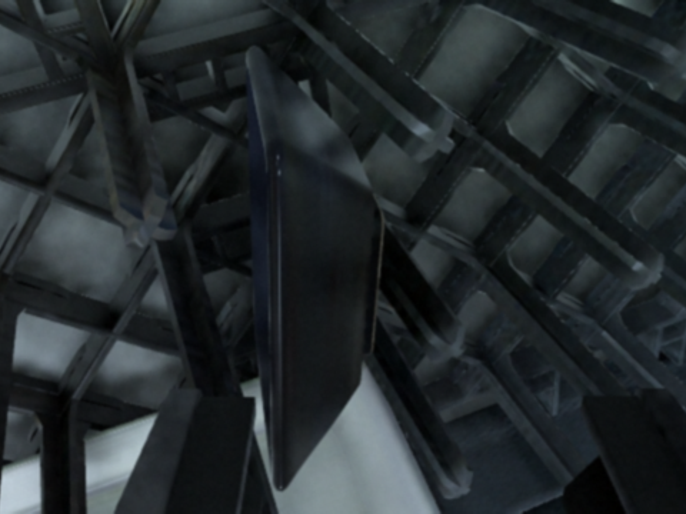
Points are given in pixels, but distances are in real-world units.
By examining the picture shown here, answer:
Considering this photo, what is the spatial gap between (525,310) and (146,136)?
5.61 inches

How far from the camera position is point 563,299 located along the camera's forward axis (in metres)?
0.29

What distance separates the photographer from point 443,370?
0.31 m

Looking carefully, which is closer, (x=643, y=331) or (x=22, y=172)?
(x=22, y=172)

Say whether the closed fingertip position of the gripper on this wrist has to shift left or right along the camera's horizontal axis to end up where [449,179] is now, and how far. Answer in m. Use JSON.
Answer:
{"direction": "right", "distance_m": 0.025}

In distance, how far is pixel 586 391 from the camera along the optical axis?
20.7cm

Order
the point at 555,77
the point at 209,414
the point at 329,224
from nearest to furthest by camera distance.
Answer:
the point at 209,414 < the point at 329,224 < the point at 555,77

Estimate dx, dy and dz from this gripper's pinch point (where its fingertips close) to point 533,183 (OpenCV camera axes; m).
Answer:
(0.043, -0.048, 0.093)

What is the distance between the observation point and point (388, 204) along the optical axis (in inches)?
9.24

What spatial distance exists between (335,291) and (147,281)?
0.268ft

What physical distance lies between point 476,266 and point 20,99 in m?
0.15

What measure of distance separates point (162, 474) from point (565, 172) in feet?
0.65

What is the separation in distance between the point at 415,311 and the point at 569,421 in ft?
0.62

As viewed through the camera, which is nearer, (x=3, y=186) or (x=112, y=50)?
(x=112, y=50)

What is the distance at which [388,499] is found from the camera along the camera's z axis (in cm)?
21.7

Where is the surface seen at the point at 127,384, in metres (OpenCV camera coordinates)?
(-0.078, 0.047, 0.253)

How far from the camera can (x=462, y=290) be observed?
0.856 feet

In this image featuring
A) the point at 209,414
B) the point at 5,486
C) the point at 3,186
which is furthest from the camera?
the point at 5,486

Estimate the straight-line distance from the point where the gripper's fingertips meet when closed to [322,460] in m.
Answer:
0.14

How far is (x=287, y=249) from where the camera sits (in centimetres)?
13.2

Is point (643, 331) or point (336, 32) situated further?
point (643, 331)

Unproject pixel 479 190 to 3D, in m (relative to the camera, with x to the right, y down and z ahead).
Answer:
(0.051, -0.025, 0.260)

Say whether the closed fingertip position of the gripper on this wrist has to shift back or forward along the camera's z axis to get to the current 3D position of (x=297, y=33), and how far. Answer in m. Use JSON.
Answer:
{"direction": "forward", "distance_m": 0.082}

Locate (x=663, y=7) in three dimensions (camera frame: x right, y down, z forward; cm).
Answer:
(10.7, -8.4, 23.4)

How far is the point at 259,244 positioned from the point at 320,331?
5.8 cm

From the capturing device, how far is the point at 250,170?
0.19 metres

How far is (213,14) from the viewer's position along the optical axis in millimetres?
195
